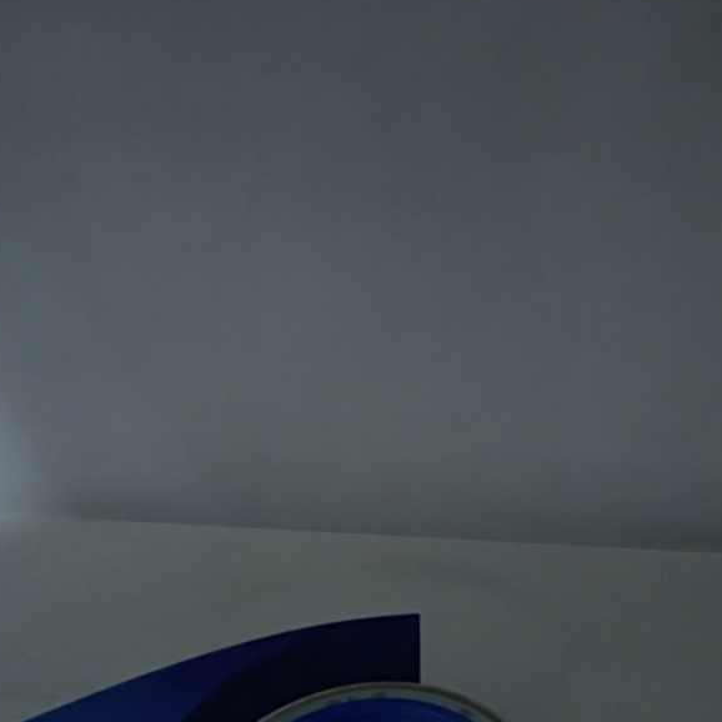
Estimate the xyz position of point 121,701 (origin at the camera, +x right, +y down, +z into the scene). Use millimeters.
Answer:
(-61, 94, 151)

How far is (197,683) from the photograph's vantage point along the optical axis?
0.510 ft

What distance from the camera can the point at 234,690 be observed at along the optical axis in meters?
0.17

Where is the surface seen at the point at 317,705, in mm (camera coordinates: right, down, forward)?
(-12, 103, 155)

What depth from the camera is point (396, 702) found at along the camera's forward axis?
0.15m

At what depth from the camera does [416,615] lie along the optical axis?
0.601 feet

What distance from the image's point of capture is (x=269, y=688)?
176 millimetres

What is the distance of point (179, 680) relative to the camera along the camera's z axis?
0.518 ft

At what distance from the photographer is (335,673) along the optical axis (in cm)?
18.2

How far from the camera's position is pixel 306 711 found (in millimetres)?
154

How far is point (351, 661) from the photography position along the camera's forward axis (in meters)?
0.18
